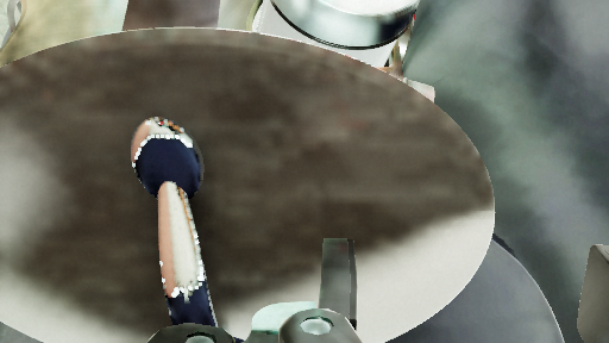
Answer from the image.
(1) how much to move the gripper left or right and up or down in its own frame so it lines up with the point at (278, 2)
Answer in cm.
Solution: Left: 4.4 centimeters, up: 5.6 centimeters.
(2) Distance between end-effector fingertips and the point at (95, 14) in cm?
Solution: 12.4 centimeters.
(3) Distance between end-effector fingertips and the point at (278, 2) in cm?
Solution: 8.8 centimeters.
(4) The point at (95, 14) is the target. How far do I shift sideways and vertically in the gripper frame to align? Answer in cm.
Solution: Left: 9.6 centimeters, up: 5.2 centimeters.
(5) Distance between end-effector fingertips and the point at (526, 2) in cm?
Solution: 37.2 centimeters.
